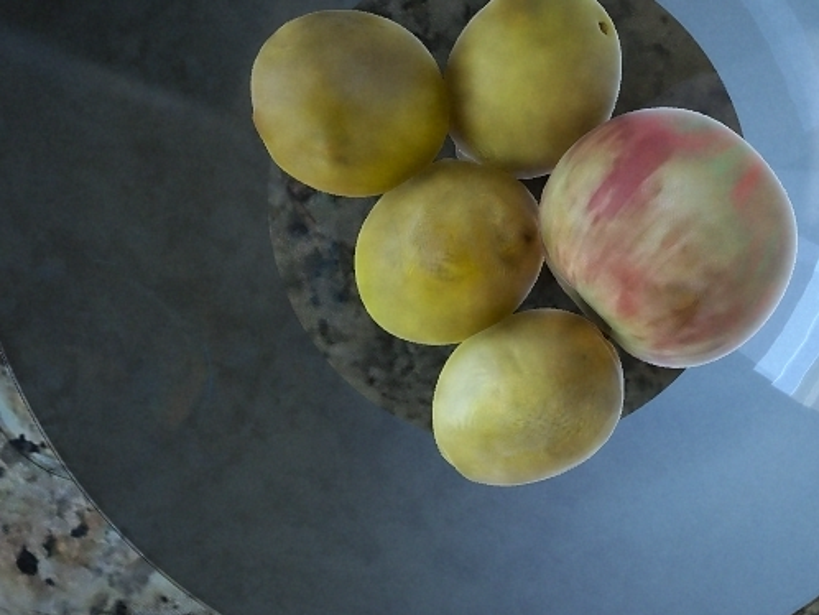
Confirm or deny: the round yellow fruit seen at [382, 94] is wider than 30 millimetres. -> Yes.
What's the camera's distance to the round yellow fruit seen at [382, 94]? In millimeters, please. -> Approximately 240 millimetres.
